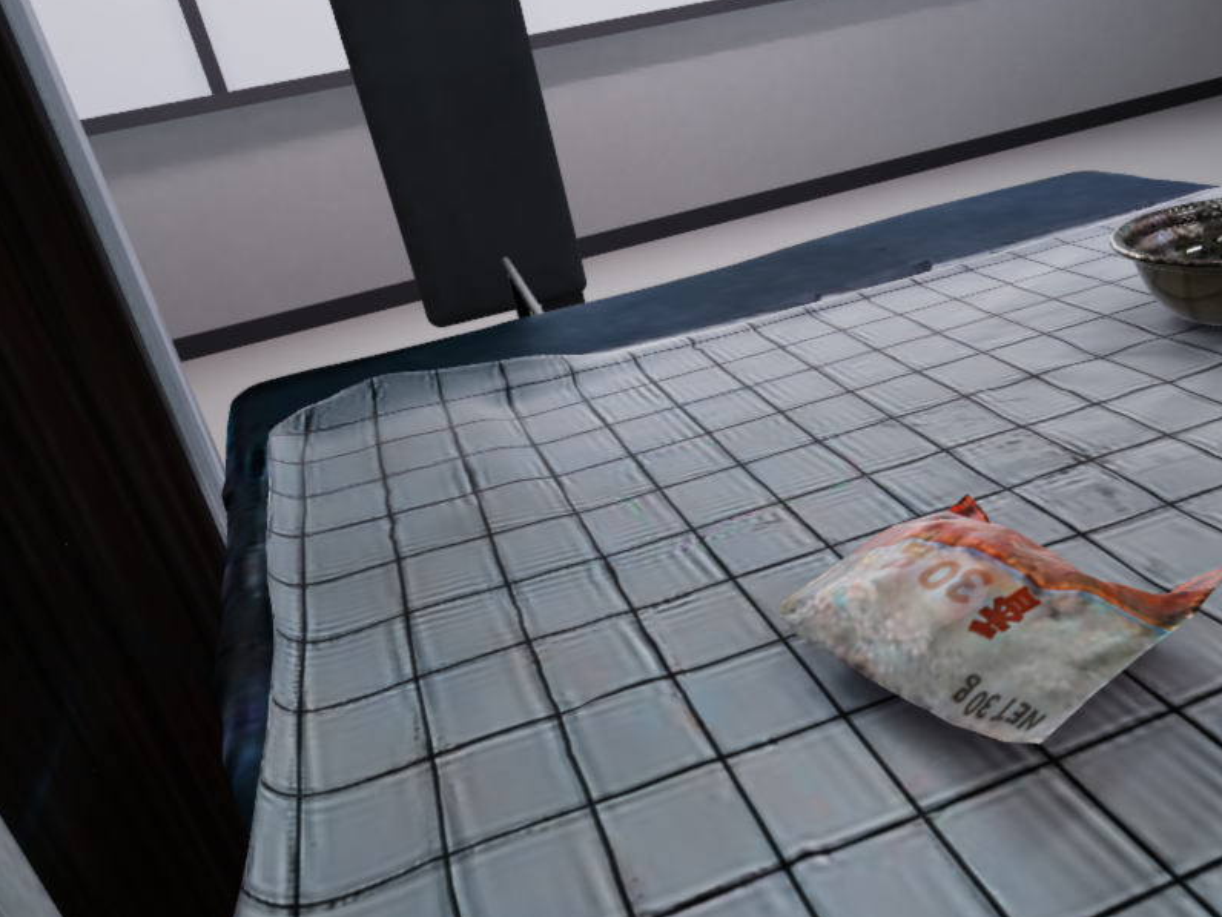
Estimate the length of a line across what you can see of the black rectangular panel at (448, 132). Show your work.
True span ≈ 21.8 cm
Endpoints: (376, 150), (546, 110)
Apparent span = √((546 - 376)² + (150 - 110)²) = 175 px
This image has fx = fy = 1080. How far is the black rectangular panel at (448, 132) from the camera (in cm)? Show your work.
Depth = focal length · true span / apparent span = 1080 · 21.8 / 175 = 134.5 cm
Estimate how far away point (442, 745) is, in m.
0.33
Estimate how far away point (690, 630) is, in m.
0.37
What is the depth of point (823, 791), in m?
0.28
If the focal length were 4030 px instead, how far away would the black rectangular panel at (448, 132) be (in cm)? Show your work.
Depth = focal length · true span / apparent span = 4030 · 21.8 / 175 = 502.0 cm
